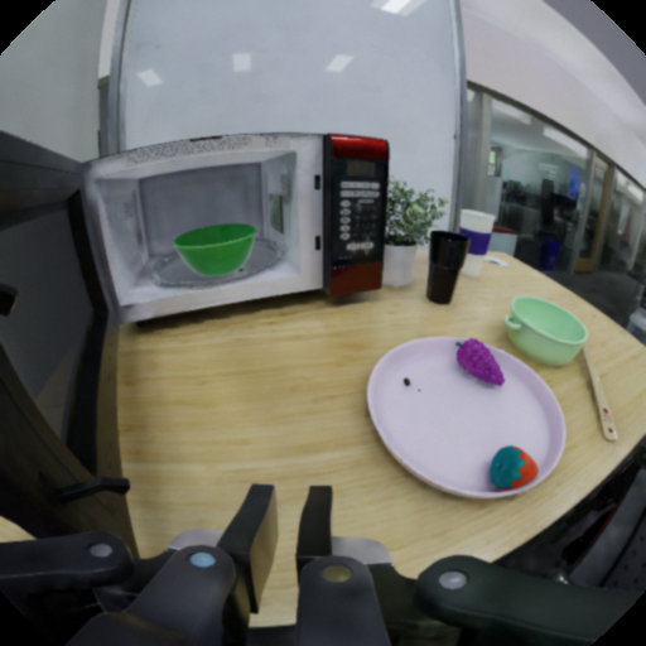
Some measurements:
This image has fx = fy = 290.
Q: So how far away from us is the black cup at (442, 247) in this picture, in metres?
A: The camera is 0.462 m from the black cup at (442, 247).
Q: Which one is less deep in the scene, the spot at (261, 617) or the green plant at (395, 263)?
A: Going with the spot at (261, 617).
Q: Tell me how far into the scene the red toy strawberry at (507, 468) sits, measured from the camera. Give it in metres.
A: Roughly 0.192 m.
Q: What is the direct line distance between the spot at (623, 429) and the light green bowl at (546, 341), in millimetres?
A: Close to 190 mm.
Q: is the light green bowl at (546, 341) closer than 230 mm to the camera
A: No
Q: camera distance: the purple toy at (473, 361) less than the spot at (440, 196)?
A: Yes
